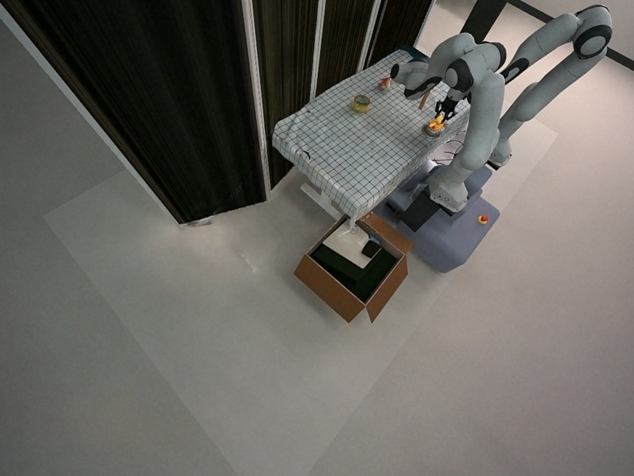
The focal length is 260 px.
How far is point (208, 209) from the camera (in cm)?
185.5
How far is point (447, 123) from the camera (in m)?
1.727
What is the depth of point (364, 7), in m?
1.550
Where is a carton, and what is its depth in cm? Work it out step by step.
Location: (349, 289)
Endpoints: (326, 303), (388, 224)
Size in the image = √((388 - 326)² + (303 - 224)²) = 100 px
Actual size ≈ 62.2 cm
Depth = focal length × actual size / size in the image = 260 × 62.2 / 100 = 161.7 cm
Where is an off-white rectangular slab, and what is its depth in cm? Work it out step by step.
Location: (343, 243)
Endpoints: (335, 230), (369, 260)
Size in the image = √((369 - 335)² + (260 - 230)²) = 45 px
Actual size ≈ 26.6 cm
Depth = focal length × actual size / size in the image = 260 × 26.6 / 45 = 153.7 cm
